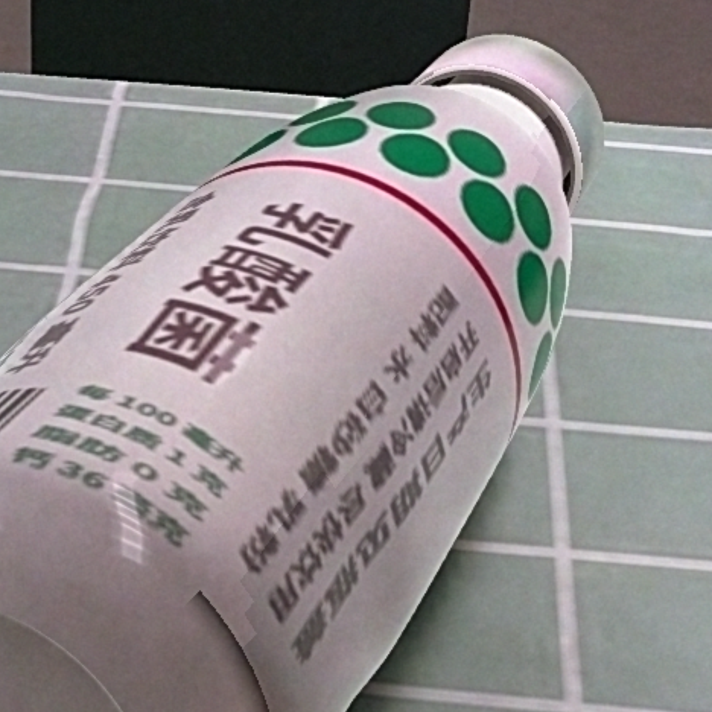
Is pixel x=38, y=139 more in the foreground than the white bottle at x=391, y=280? Format: JSON

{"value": false}

Quick one: depth of pixel x=197, y=559 (millimetres)? Format: JSON

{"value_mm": 243}

Report the depth value at pixel x=435, y=186. (in millimetres) Format: JSON

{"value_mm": 324}

Judging from the image, how far is the white bottle at x=391, y=280 from pixel x=197, y=559 (millimetres)? Format: JSON

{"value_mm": 71}

Determine whether pixel x=81, y=233 is positioned at a distance of less than 700 mm from the camera. Format: JSON

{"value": true}

How far from the camera would you say pixel x=425, y=312 is (millimetres)? Format: JSON

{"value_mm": 301}

